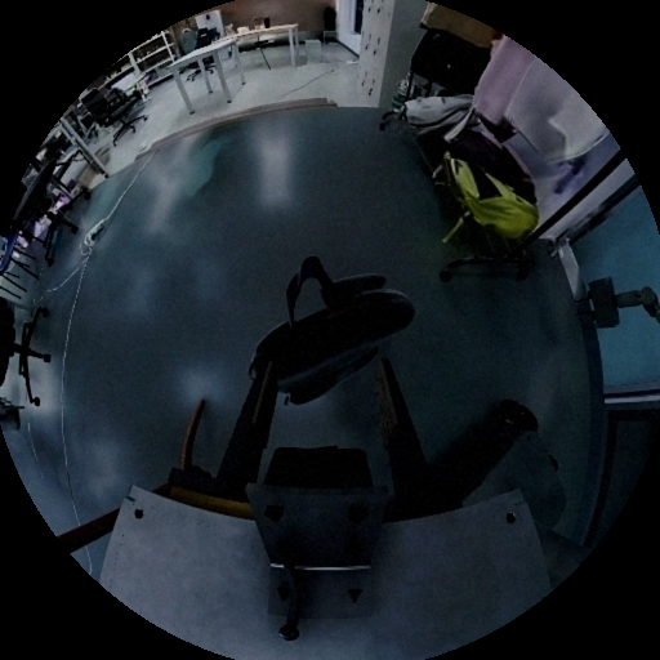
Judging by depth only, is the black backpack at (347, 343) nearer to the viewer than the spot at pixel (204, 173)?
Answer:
yes
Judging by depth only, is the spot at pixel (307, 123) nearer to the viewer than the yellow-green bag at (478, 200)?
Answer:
no
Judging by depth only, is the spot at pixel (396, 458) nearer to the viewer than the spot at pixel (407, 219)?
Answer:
yes
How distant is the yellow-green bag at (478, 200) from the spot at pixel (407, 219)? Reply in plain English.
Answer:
Best guess: 31.9cm.
